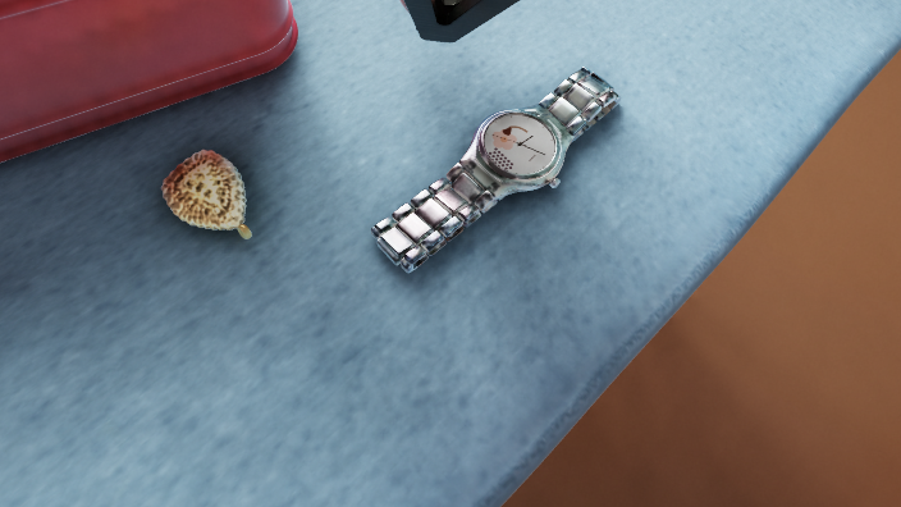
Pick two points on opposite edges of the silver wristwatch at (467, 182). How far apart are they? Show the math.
True size ≈ 9.3 cm
Endpoints: (374, 238), (618, 94)
Apparent size = √((618 - 374)² + (238 - 94)²) = 283 px
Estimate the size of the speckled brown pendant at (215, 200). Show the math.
True size ≈ 3.0 cm
Endpoints: (179, 164), (251, 236)
Apparent size = √((251 - 179)² + (236 - 164)²) = 102 px
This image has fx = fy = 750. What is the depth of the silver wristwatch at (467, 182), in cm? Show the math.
Depth = focal length × true size / apparent size = 750 × 9.3 / 283 = 24.6 cm
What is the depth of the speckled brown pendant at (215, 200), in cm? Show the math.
Depth = focal length × true size / apparent size = 750 × 3.0 / 102 = 22.1 cm
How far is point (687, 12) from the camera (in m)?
0.29
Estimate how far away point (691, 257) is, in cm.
23.9
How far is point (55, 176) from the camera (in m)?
0.22
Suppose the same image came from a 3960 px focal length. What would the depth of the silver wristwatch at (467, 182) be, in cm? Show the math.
Depth = focal length × true size / apparent size = 3960 × 9.3 / 283 = 130.1 cm
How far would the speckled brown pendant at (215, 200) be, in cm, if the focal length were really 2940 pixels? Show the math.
Depth = focal length × true size / apparent size = 2940 × 3.0 / 102 = 86.5 cm
